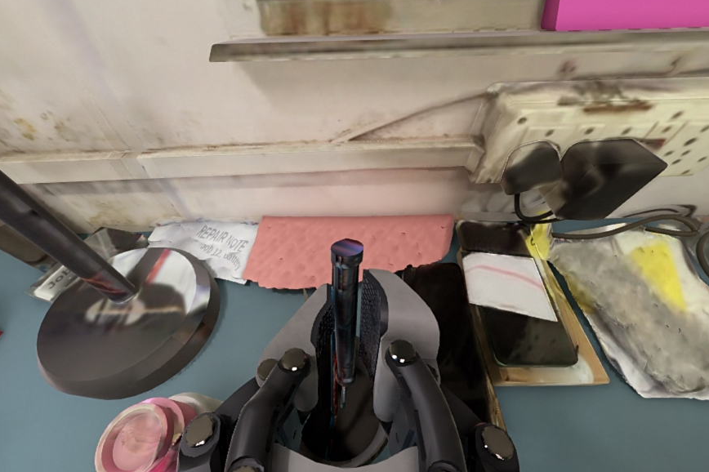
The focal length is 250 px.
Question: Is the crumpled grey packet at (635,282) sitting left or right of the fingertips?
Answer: right

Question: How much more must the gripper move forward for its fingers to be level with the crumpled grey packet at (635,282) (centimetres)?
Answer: 12.3

